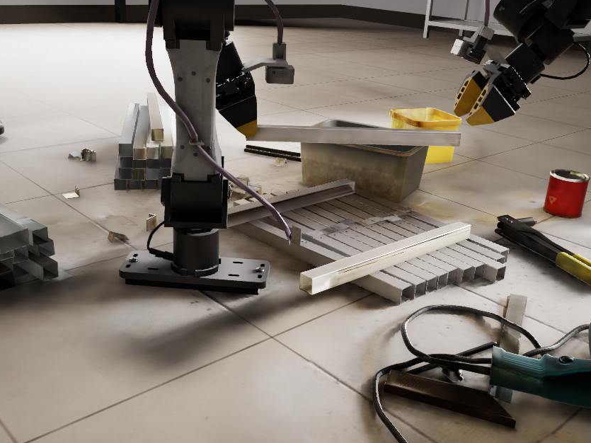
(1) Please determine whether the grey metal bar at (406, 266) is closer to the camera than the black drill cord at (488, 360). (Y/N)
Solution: N.
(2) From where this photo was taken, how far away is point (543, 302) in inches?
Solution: Approximately 36.4 in.
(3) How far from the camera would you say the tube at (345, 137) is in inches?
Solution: Approximately 41.8 in.
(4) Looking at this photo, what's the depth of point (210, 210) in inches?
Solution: Approximately 34.9 in.
